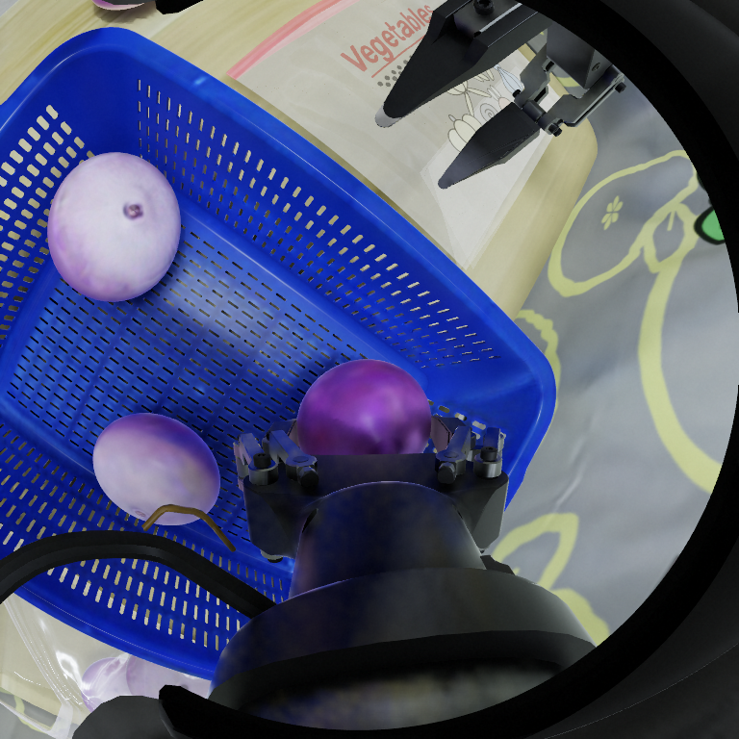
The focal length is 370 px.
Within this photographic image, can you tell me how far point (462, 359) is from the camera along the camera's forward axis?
231mm

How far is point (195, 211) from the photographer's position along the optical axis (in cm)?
20.7

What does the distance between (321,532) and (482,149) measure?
17.8 centimetres

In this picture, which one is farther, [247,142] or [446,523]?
[247,142]

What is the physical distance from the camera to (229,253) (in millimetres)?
220

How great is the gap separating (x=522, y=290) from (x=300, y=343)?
0.215 m

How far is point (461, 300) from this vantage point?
17.7cm

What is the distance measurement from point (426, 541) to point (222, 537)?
41mm

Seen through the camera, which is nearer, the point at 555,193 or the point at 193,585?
the point at 193,585

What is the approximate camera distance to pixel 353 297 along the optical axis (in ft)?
0.740

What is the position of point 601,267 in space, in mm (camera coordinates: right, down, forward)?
(196, -86, 264)

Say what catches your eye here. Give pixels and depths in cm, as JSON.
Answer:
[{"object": "blue plastic basket", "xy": [523, 409], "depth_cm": 21.3}, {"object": "onion", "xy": [140, 461], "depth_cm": 15.7}]

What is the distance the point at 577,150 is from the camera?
342 mm

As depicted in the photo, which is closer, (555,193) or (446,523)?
(446,523)

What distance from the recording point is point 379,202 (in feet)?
0.501

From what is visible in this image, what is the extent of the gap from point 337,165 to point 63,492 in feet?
0.806

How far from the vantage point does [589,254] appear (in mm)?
289

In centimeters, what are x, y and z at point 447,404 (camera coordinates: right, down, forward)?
(5.6, 2.5, 26.0)
